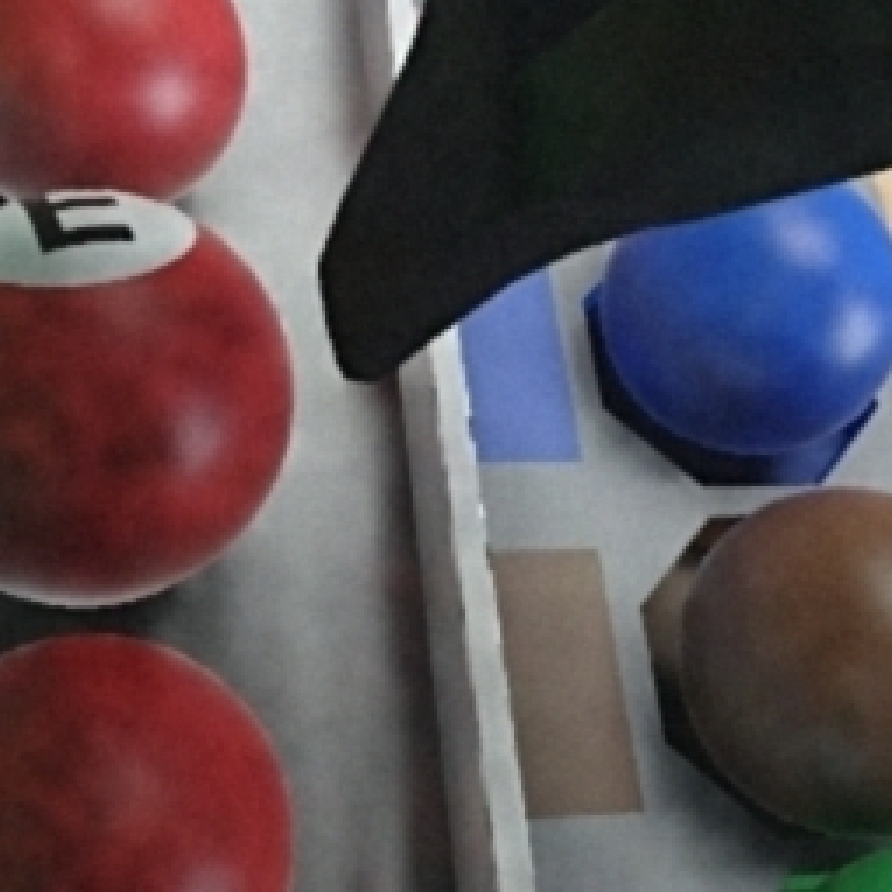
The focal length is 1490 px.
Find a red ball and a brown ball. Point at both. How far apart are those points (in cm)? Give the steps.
Red ball: at (1, 890), depth ≈ 9.2 cm
Brown ball: at (834, 725), depth ≈ 11.7 cm
Offset across the image ≈ 5.9 cm
Depth offset = 11.7 − 9.2 = 2.5 cm
Straight-line distance = √(offset across the image² + depth offset²) = √(5.9² + 2.5²) = 6.4 cm
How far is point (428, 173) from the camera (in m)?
0.099
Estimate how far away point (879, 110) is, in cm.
7.3
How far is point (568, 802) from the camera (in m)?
0.127
